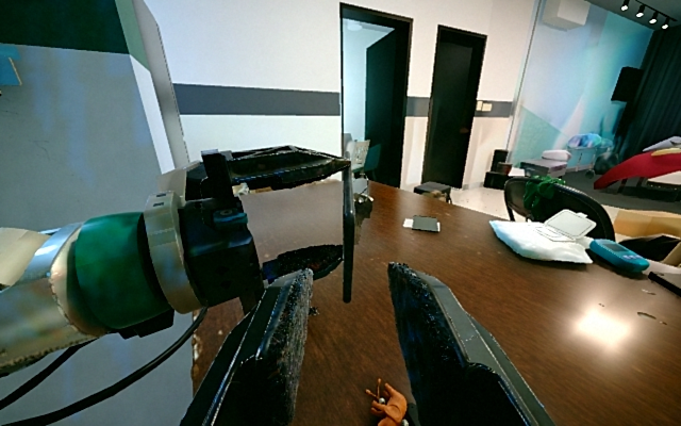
sideways + vertical offset from gripper axis to the keychain at pixel (395, 416)
[centimetres] A rough figure will do.
4 right / 16 down
Would the gripper have to move left or right to meet point (34, 242)?
left
Relative to the gripper, how far over to the left or right is point (198, 164) in centimetres? A rough figure will do.
13 left
Operator question: how far should I jog the arm left/right and up/down to center on point (342, 425) in centimetres? A rough figure will do.
0 left / 18 down
Determine the axial distance between the fingertips and the keychain at pixel (395, 416). [centimetres] A rough figure will do. Just the number.
3
What distance is the black framed card holder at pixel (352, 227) from the camera at in centimetres? A rough figure will do. Just the number.
11
